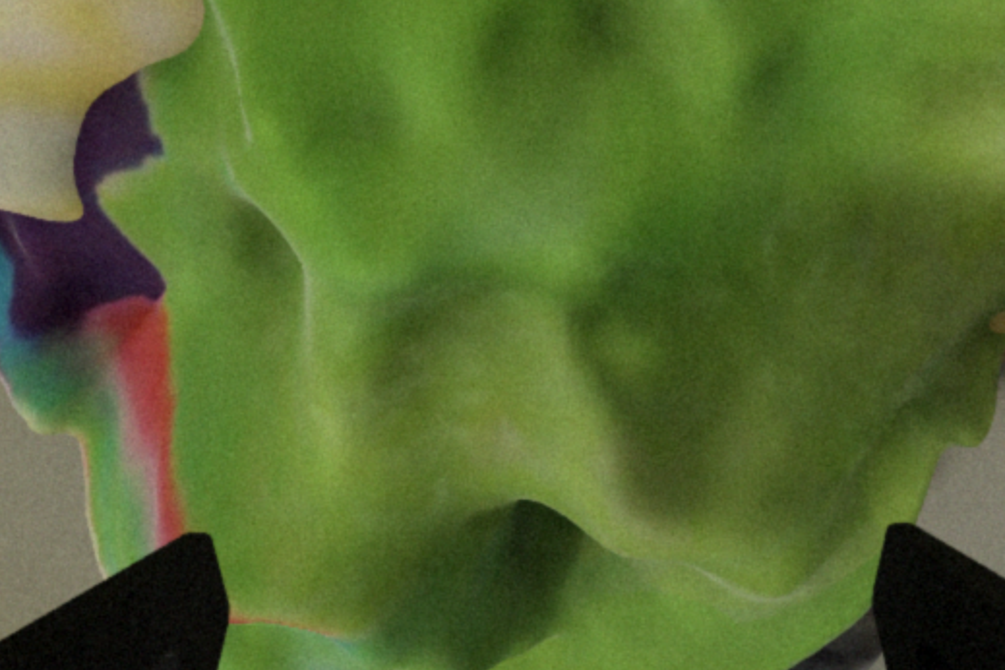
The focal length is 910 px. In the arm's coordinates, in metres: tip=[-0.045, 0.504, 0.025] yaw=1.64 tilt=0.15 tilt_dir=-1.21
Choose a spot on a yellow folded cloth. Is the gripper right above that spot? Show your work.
Yellow folded cloth: pixel (0, 99)
Where the gripper would land: (609, 294)
Gap right in the image ≈ -0.157 m
Gap up in the image ≈ 0.017 m
Image right, in the arm's axes = (cos(yaw), sin(yaw)) = (cos(1.64), sin(1.64)) = (-0.069, 0.998)
Image up, in the arm's axes = (-sin(yaw), cos(yaw)) = (-0.998, -0.069)
Move = gap right * image right + gap up * image up = -0.157 * (-0.069, 0.998) + 0.017 * (-0.998, -0.069) = (-0.006, -0.158) m
New position = tip + move = (-0.045, 0.504) + (-0.006, -0.158) = (-0.051, 0.346) m
Distance to move = sqrt((-0.006)^2 + (-0.158)^2) = 0.158 m
Lined up (within 0.02 m)? 0.158 >= 0.02, so no
